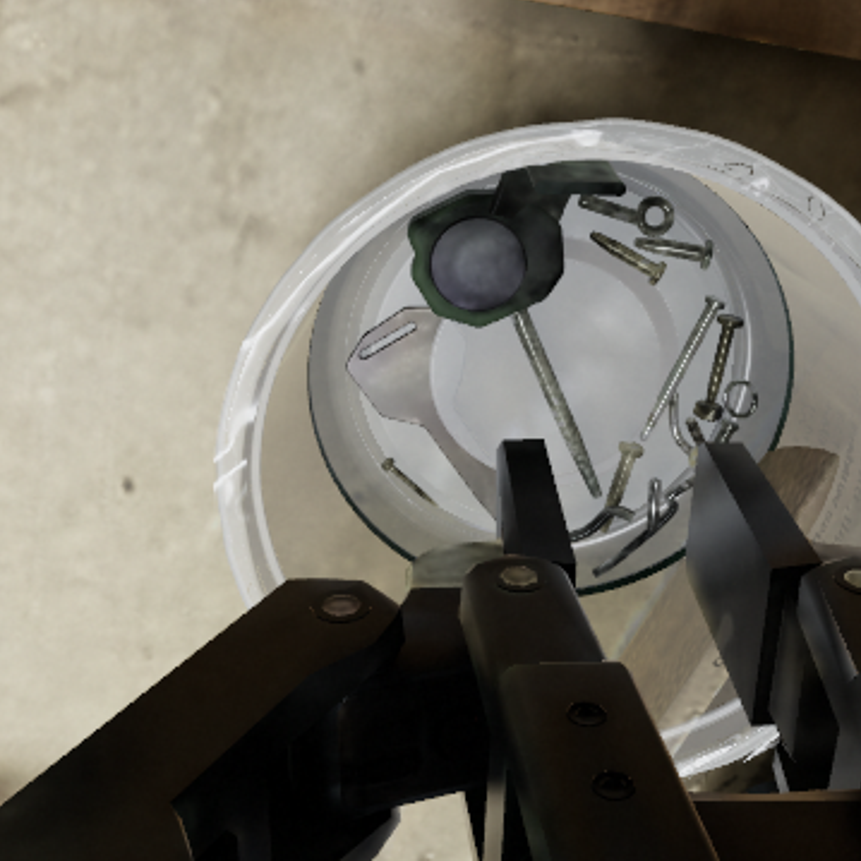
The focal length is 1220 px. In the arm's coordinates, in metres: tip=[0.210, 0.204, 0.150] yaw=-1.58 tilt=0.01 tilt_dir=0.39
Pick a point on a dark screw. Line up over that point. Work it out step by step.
Dark screw: pixel (706, 408)
Spot straight below the gripper: (555, 333)
Gap right in the image ~ 0.031 m
Gap up in the image ~ -0.015 m
Image right, in the arm's axes = (cos(yaw), sin(yaw)) = (cos(-1.58), sin(-1.58)) = (-0.009, -1.000)
Image up, in the arm's axes = (-sin(yaw), cos(yaw)) = (1.000, -0.009)
Move = gap right * image right + gap up * image up = 0.031 * (-0.009, -1.000) + (-0.015) * (1.000, -0.009) = (-0.015, -0.031) m
Goal = tip + move = (0.210, 0.204) + (-0.015, -0.031) = (0.195, 0.173) m
Distance to move = sqrt((-0.015)**2 + (-0.031)**2) = 0.034 m
Already lined up (within 0.02 m)? 0.034 >= 0.02, so no
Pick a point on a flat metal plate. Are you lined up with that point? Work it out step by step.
Flat metal plate: pixel (394, 372)
Spot straight below the gripper: (555, 333)
Gap right in the image ~ -0.033 m
Gap up in the image ~ -0.009 m
Image right, in the arm's axes = (cos(yaw), sin(yaw)) = (cos(-1.58), sin(-1.58)) = (-0.009, -1.000)
Image up, in the arm's axes = (-sin(yaw), cos(yaw)) = (1.000, -0.009)
Move = gap right * image right + gap up * image up = -0.033 * (-0.009, -1.000) + (-0.009) * (1.000, -0.009) = (-0.009, 0.033) m
Goal = tip + move = (0.210, 0.204) + (-0.009, 0.033) = (0.201, 0.237) m
Distance to move = sqrt((-0.009)**2 + 0.033**2) = 0.034 m
Lined up (within 0.02 m)? 0.034 >= 0.02, so no
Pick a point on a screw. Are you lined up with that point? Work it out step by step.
Screw: pixel (706, 250)
Spot straight below the gripper: (555, 333)
Gap right in the image ~ 0.028 m
Gap up in the image ~ 0.019 m
Image right, in the arm's axes = (cos(yaw), sin(yaw)) = (cos(-1.58), sin(-1.58)) = (-0.009, -1.000)
Image up, in the arm's axes = (-sin(yaw), cos(yaw)) = (1.000, -0.009)
Move = gap right * image right + gap up * image up = 0.028 * (-0.009, -1.000) + 0.019 * (1.000, -0.009) = (0.019, -0.028) m
Goal = tip + move = (0.210, 0.204) + (0.019, -0.028) = (0.229, 0.176) m
Distance to move = sqrt(0.019**2 + (-0.028)**2) = 0.034 m
Lined up (within 0.02 m)? 0.034 >= 0.02, so no
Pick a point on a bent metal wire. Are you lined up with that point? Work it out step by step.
Bent metal wire: pixel (665, 519)
Spot straight below the gripper: (555, 333)
Gap right in the image ~ 0.024 m
Gap up in the image ~ -0.039 m
Image right, in the arm's axes = (cos(yaw), sin(yaw)) = (cos(-1.58), sin(-1.58)) = (-0.009, -1.000)
Image up, in the arm's axes = (-sin(yaw), cos(yaw)) = (1.000, -0.009)
Move = gap right * image right + gap up * image up = 0.024 * (-0.009, -1.000) + (-0.039) * (1.000, -0.009) = (-0.039, -0.024) m
Goal = tip + move = (0.210, 0.204) + (-0.039, -0.024) = (0.171, 0.180) m
Distance to move = sqrt((-0.039)**2 + (-0.024)**2) = 0.046 m
Lined up (within 0.02 m)? 0.046 >= 0.02, so no
